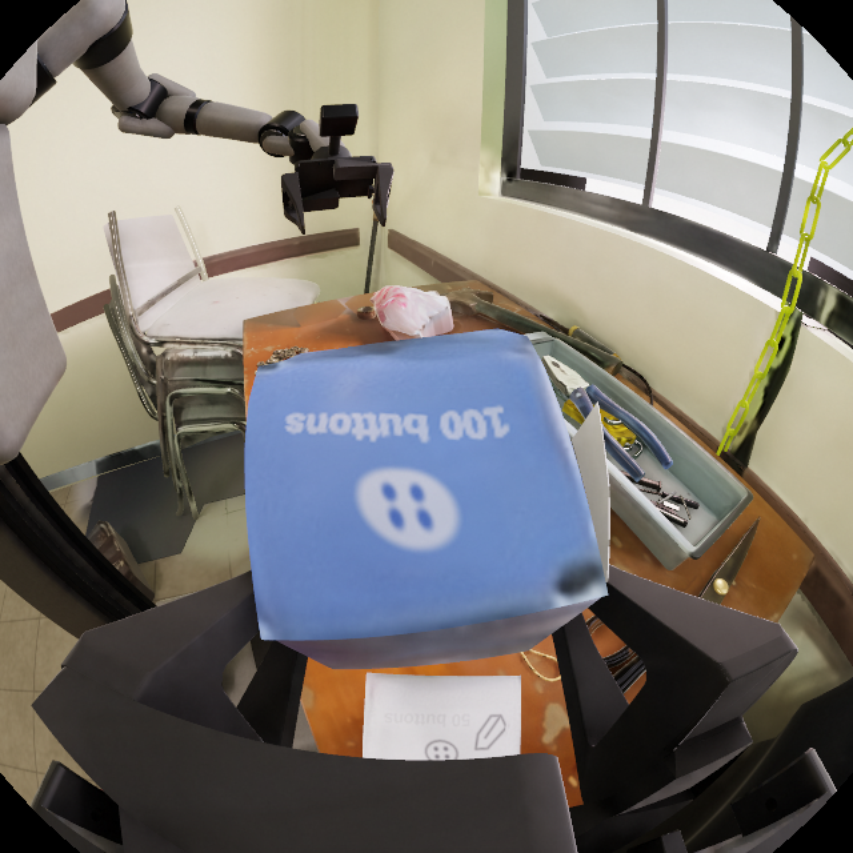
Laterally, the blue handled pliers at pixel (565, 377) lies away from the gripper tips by 6.0 inches to the right.
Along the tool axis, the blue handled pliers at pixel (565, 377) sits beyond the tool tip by 11.9 inches.
